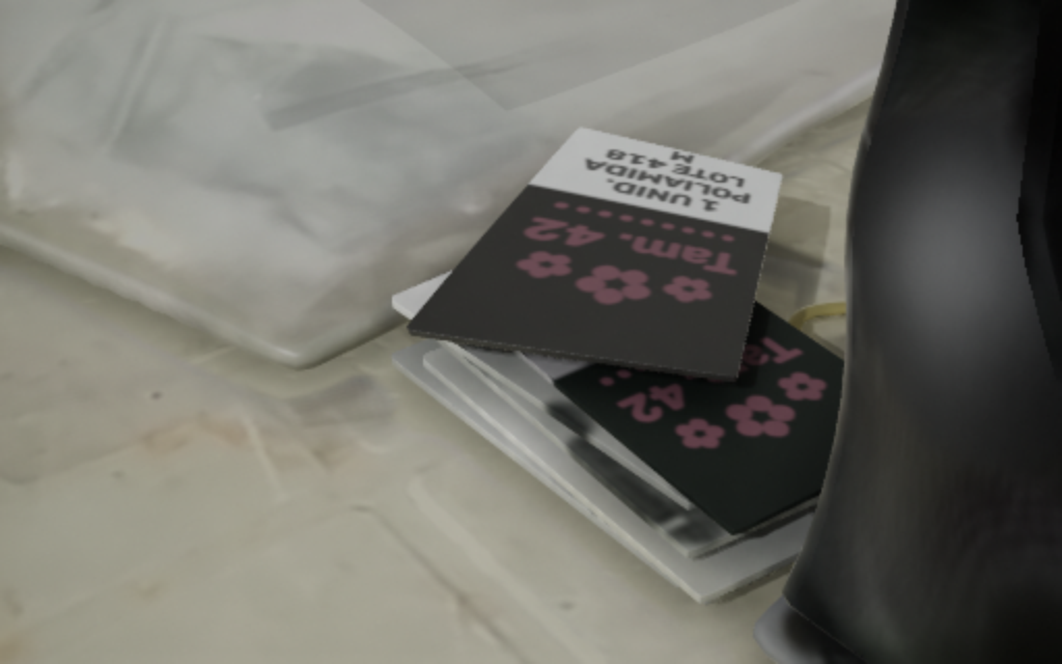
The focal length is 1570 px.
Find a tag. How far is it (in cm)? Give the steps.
Position in the image: (677, 218)
Edges: (487, 229), (757, 289)
Size in pixels = √((757 - 487)² + (289 - 229)²) = 277 px
Physical size ≈ 4.6 cm
Depth = focal length · physical size / size in pixels = 1570 · 4.6 / 277 = 26.1 cm
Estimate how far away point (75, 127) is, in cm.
30.5
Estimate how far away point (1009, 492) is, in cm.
15.9
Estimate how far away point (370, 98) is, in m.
0.307
